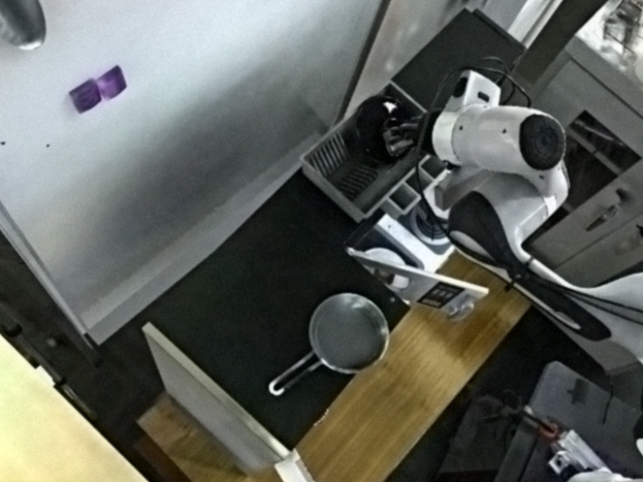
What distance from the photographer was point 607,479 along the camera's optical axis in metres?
1.313

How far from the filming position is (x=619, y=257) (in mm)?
1938

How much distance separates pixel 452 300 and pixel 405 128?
1.103 ft

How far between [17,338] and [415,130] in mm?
1219

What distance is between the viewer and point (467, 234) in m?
0.838

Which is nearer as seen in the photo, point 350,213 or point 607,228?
point 350,213

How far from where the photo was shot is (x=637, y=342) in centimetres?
81.6

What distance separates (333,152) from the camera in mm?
1105

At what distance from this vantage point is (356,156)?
112.7 centimetres

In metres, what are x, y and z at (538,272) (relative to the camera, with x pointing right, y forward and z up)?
(0.281, 0.826, -0.041)

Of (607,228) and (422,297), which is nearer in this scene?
(422,297)

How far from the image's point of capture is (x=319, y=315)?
1.004 meters

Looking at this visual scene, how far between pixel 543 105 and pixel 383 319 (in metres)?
1.036

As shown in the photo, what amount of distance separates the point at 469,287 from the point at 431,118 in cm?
30.7

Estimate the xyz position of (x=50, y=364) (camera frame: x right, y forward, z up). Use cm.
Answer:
(-74.9, 179.5, -34.4)

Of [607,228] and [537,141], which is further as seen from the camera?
[607,228]

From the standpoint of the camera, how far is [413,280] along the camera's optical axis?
1.137m
